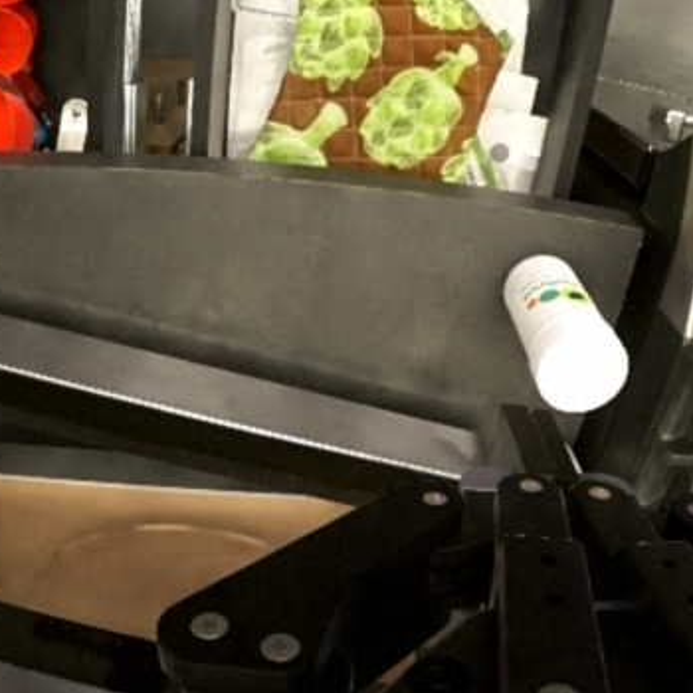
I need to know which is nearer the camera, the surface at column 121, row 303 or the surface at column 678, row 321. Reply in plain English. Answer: The surface at column 678, row 321, by the look of it.
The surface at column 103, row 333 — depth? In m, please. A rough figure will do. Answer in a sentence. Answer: It's 0.49 m away.
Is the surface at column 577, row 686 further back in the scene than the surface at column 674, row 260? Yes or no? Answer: no
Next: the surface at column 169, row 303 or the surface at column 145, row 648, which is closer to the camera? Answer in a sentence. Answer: The surface at column 145, row 648 is closer to the camera.
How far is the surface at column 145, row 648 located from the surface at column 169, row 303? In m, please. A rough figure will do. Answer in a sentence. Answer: It comes to 0.25 m.
